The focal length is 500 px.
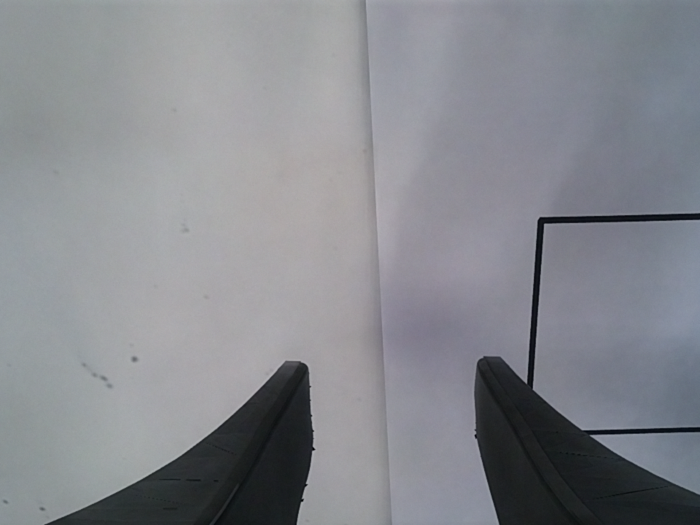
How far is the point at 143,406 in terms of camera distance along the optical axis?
7.42 inches

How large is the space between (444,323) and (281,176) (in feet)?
0.235

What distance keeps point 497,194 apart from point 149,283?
0.386 ft

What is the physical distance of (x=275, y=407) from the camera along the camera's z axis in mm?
98

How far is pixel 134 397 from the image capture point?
0.187 meters

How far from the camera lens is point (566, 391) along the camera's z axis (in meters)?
0.173

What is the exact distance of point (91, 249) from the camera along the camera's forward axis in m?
0.170

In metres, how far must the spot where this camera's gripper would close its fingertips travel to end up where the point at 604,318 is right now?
0.085

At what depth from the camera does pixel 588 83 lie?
141mm

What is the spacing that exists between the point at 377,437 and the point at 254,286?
7.3 cm

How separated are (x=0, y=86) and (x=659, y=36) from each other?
0.627 feet

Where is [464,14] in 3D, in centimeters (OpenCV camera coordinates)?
(3.2, -6.8, 13.8)

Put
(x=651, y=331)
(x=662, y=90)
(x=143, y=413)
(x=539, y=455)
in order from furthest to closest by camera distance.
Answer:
(x=143, y=413) > (x=651, y=331) > (x=662, y=90) > (x=539, y=455)

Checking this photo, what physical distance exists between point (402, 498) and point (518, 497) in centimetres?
11.8

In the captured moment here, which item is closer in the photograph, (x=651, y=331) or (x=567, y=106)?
(x=567, y=106)

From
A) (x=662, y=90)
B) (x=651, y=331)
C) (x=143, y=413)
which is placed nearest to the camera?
(x=662, y=90)

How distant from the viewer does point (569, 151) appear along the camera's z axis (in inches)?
5.79

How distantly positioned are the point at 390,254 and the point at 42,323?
4.85 inches

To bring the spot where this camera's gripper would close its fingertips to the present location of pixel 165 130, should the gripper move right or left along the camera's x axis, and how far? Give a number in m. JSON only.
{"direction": "left", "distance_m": 0.066}

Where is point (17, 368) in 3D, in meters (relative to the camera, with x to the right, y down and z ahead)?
(-0.119, 0.038, 0.187)

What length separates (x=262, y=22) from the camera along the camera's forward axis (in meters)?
0.144

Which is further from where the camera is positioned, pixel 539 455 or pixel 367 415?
pixel 367 415

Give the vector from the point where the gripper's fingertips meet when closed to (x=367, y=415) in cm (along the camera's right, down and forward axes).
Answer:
(-0.4, 2.4, 6.1)

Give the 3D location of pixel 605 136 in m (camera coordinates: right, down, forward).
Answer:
(0.076, -0.037, 0.145)

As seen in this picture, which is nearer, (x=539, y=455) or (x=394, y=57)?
(x=539, y=455)

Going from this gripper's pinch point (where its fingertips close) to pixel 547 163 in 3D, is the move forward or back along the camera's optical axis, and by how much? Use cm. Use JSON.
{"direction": "forward", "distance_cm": 2.6}

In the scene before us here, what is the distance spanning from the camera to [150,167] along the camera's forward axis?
16.0 cm
